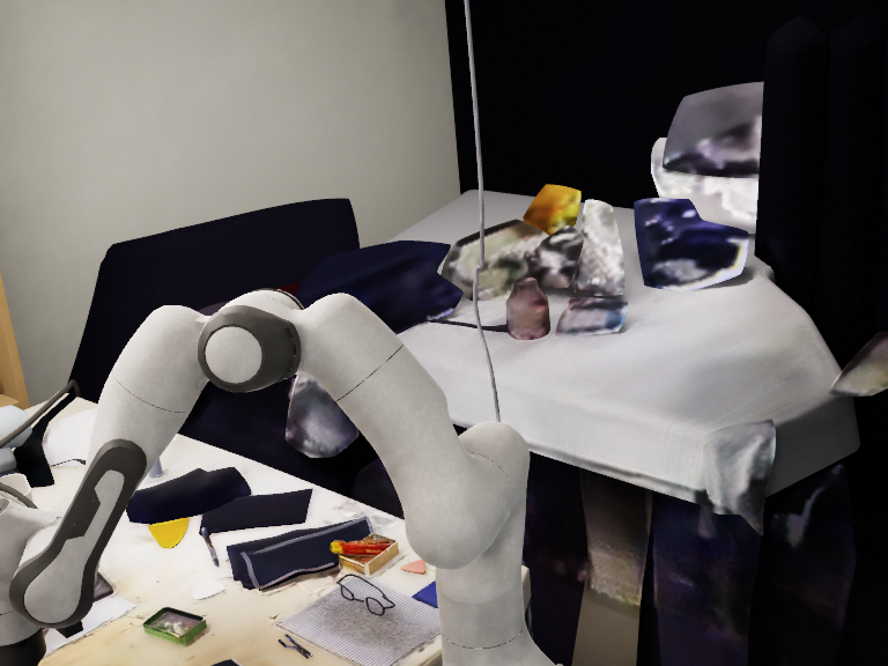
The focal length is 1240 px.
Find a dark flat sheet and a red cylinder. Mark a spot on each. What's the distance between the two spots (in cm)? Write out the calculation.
Dark flat sheet: pixel (279, 513), depth ≈ 224.4 cm
Red cylinder: pixel (353, 547), depth ≈ 204.8 cm
Offset across the image ≈ 15.0 cm
Depth offset = 224.4 - 204.8 = 19.6 cm
Straight-line distance = √(offset across the image² + depth offset²) = √(15.0² + 19.6²) = 24.7 cm
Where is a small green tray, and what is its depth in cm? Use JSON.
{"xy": [156, 634], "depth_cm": 191.2}
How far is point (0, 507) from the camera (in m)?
1.577
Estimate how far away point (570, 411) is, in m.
2.581
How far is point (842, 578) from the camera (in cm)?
252.2
